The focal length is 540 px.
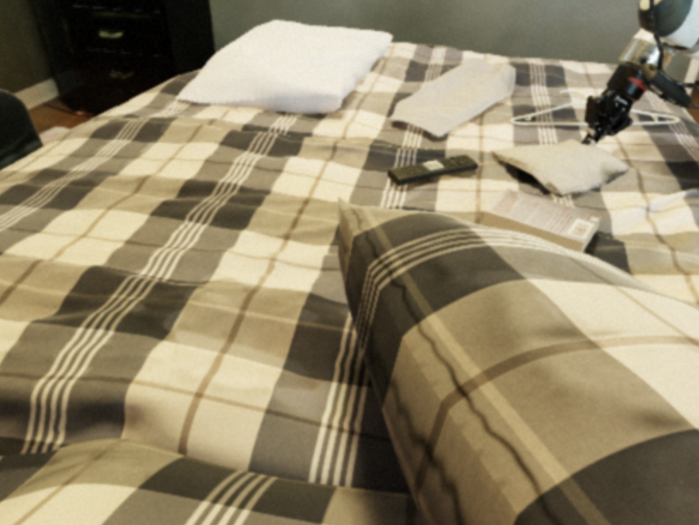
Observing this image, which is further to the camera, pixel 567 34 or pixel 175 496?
pixel 567 34

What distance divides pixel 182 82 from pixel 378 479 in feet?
4.22

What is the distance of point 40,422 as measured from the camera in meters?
0.59

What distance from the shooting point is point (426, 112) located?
4.337 ft

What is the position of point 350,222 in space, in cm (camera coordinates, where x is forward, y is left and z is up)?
(54.6, -0.1, 4.1)

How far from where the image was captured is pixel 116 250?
0.83 metres

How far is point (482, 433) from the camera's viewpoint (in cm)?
27.2

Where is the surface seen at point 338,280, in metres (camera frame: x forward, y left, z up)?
(0.807, 0.015, -0.025)

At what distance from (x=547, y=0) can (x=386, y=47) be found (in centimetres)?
140.4

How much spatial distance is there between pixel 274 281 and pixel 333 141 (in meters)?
0.51

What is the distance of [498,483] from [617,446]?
0.06 m

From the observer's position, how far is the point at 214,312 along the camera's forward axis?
70.4 centimetres

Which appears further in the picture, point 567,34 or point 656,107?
point 567,34

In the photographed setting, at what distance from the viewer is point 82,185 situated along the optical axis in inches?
39.82

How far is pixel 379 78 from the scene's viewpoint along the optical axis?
1572 mm

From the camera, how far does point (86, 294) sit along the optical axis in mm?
730

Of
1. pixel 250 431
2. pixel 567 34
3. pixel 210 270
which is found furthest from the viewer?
pixel 567 34
